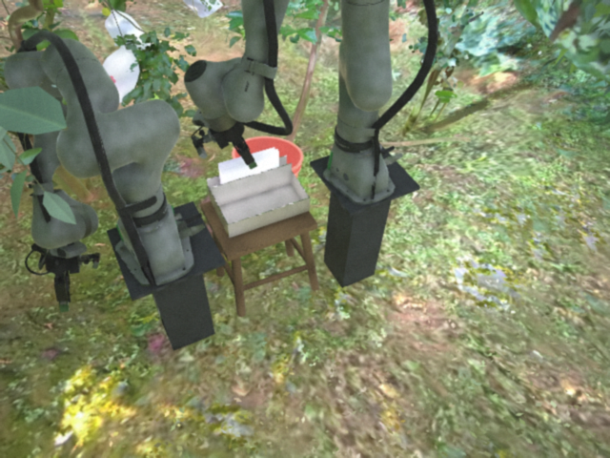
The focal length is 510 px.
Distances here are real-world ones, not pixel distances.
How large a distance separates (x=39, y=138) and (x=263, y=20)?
0.651 metres

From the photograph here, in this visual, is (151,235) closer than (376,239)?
Yes

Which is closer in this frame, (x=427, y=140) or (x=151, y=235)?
(x=151, y=235)

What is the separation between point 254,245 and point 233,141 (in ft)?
1.006

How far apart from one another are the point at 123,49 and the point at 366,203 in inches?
32.85

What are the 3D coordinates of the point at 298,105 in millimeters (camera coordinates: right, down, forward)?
(-27, -541, 2237)

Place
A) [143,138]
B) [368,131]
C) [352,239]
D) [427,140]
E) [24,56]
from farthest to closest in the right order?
[427,140], [352,239], [368,131], [24,56], [143,138]

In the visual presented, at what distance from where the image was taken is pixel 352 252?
65.73 inches

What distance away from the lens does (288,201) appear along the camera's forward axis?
160.5 centimetres

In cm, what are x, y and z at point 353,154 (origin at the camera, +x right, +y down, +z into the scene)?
(13.3, -20.7, 140.8)

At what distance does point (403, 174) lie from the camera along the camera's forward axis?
1.521 meters

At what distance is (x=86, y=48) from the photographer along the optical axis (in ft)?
3.753

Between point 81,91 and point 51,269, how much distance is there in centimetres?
62.4

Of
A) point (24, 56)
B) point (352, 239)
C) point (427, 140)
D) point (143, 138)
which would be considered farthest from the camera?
point (427, 140)

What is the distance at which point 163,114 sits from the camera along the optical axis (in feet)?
3.514

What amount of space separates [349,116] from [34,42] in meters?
0.762

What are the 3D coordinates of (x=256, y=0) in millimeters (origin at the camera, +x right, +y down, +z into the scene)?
(-102, -484, 1082)

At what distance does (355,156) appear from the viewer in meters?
1.409

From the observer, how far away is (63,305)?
4.855 ft

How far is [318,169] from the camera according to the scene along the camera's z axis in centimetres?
152.2

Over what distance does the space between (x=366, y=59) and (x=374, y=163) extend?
0.330m

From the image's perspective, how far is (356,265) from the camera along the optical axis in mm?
1749

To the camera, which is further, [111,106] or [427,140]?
[427,140]
